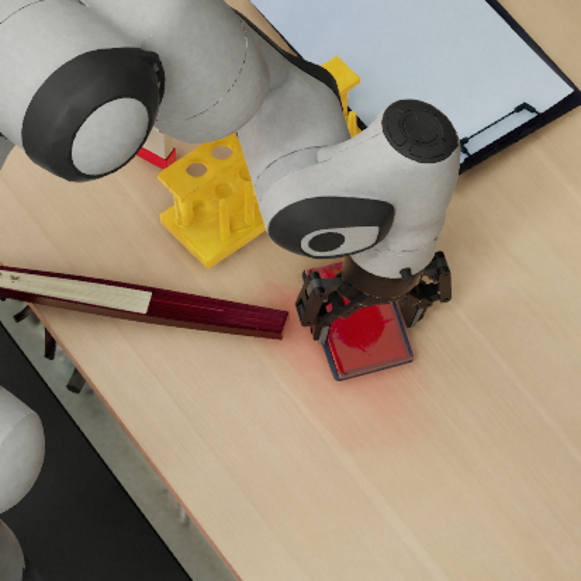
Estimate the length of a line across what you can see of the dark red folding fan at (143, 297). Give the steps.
Actual span ≈ 3.6 cm
Edges: (140, 321), (146, 285)
Span in the image = sqrt((146 - 140)^2 + (321 - 285)^2) = 36 px
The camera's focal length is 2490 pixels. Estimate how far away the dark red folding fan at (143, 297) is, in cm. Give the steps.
Depth = focal length * actual span / span in the image = 2490 * 3.6 / 36 = 249.0 cm
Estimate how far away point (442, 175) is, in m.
2.159
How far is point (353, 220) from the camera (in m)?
2.153
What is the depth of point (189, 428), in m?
2.379
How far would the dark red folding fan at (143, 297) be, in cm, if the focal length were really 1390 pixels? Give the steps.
Depth = focal length * actual span / span in the image = 1390 * 3.6 / 36 = 139.0 cm
